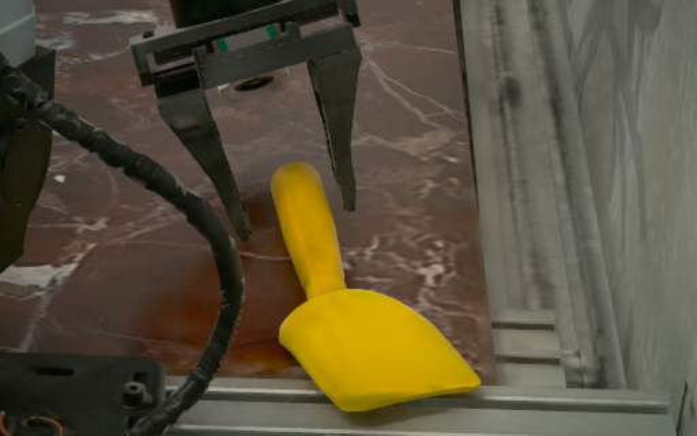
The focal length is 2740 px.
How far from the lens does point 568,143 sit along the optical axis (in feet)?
4.780

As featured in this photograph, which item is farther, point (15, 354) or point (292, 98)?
point (292, 98)

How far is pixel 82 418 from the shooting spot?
108.1 cm

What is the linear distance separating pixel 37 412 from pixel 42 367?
3.6 centimetres

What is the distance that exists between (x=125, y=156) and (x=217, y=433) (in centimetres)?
15.8

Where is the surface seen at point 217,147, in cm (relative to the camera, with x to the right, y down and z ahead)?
(-5.8, -3.1, 121.5)

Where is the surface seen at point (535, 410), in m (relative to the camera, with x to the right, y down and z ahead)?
(0.077, 0.079, 1.129)

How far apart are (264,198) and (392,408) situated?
196mm

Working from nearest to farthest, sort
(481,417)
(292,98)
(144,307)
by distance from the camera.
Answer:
(481,417) → (144,307) → (292,98)

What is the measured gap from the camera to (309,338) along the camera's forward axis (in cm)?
114.3

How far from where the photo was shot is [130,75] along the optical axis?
1408mm

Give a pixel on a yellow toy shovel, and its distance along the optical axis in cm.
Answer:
[347,349], 113.4 cm

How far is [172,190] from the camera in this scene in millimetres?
1013

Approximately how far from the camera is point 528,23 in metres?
1.600

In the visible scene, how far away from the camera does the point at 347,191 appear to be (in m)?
1.237

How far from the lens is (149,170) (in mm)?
1008

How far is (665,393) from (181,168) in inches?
11.39

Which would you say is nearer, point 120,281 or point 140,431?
point 140,431
